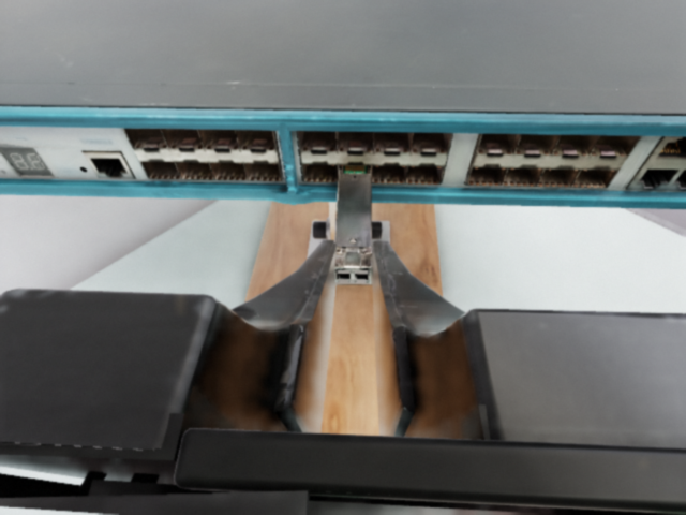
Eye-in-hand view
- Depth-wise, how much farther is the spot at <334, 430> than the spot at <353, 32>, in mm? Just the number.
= 180
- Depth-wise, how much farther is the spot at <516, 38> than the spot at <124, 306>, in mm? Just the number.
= 143
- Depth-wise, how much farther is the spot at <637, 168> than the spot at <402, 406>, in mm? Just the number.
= 97
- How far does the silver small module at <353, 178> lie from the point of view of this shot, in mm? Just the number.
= 159
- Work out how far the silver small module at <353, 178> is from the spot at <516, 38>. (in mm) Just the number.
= 99
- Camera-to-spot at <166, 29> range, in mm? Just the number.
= 187
